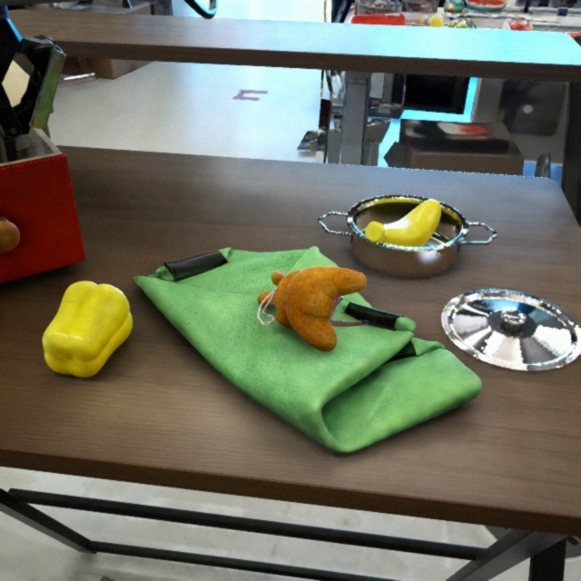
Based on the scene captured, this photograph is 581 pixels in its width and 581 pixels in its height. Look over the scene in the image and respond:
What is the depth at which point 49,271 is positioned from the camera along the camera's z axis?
0.54 metres

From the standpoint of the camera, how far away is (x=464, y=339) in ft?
1.55

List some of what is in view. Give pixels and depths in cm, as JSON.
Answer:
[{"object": "steel pot lid", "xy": [538, 341], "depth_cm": 46.8}, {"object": "yellow pepper", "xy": [72, 332], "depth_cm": 41.4}, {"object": "orange plush toy", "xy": [317, 286], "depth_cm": 41.9}, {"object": "yellow banana", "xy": [422, 224], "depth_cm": 56.3}]

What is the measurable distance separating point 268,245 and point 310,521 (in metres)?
0.75

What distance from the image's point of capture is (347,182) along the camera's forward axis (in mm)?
698

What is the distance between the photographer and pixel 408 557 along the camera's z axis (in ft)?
3.71

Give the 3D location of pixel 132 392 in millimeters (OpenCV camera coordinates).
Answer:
(-98, 64, 423)

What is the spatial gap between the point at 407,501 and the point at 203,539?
877 millimetres

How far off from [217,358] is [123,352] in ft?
0.23

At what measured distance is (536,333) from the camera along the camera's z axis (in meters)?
0.47

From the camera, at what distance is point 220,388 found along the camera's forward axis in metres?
0.43

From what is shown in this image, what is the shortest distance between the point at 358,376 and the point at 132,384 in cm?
14.3

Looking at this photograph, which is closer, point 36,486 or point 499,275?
point 499,275

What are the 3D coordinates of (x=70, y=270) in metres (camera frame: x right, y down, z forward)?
(-0.177, -0.016, 0.546)

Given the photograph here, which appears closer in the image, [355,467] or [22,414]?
[355,467]

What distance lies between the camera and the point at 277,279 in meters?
0.48

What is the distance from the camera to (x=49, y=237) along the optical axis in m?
0.51

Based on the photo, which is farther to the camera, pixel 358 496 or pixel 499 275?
pixel 499 275
